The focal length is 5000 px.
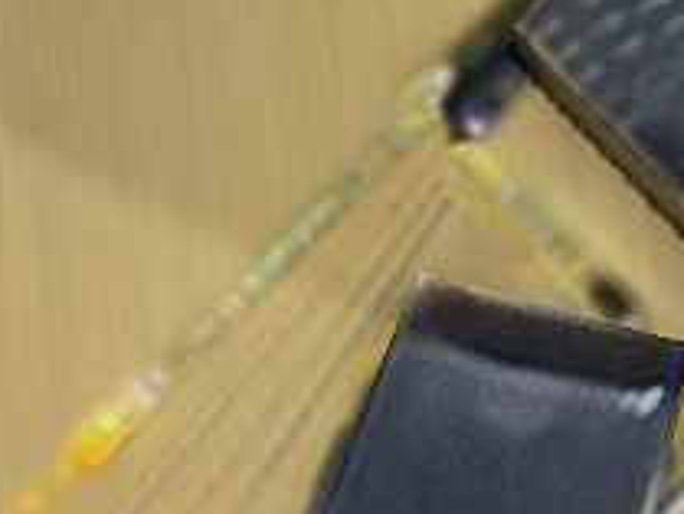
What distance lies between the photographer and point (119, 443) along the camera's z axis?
1.090 m

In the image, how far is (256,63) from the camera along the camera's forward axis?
1126 millimetres

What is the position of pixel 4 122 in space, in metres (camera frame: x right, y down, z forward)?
(-0.076, -0.030, 1.125)

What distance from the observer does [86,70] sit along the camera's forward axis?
3.704ft

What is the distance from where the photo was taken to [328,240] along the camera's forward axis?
1107mm

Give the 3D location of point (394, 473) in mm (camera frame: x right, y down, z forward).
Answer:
(11, 46, 1069)

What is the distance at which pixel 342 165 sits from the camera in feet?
3.655

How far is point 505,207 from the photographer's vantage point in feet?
3.630

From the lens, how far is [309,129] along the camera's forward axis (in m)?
1.118

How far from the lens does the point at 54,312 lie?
3.624ft

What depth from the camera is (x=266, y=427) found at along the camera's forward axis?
108.9 centimetres
